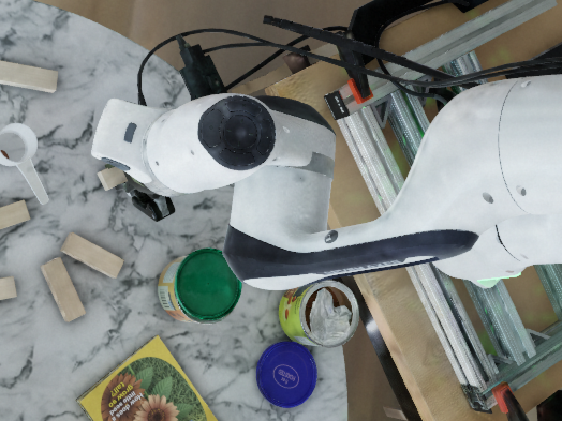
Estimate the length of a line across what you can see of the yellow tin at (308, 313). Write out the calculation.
Physical size ~ 10.2 cm
Opposite edges: (279, 313), (359, 313)
Size in pixels = 359 - 279 = 80 px
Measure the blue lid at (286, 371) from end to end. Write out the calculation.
Physical size ~ 8.6 cm
Opposite edges: (286, 340), (286, 407)
Size in pixels = 407 - 340 = 67 px
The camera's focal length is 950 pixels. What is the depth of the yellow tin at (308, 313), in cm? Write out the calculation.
Depth = focal length * physical size / size in pixels = 950 * 10.2 / 80 = 121.1 cm
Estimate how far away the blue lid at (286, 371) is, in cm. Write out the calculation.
Depth = focal length * physical size / size in pixels = 950 * 8.6 / 67 = 121.9 cm
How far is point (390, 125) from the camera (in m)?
1.37
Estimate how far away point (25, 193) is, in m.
1.15
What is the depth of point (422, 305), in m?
1.36
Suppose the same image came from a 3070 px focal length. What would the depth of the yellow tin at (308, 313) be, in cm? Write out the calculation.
Depth = focal length * physical size / size in pixels = 3070 * 10.2 / 80 = 391.4 cm
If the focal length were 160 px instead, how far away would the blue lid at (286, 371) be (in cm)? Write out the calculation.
Depth = focal length * physical size / size in pixels = 160 * 8.6 / 67 = 20.5 cm
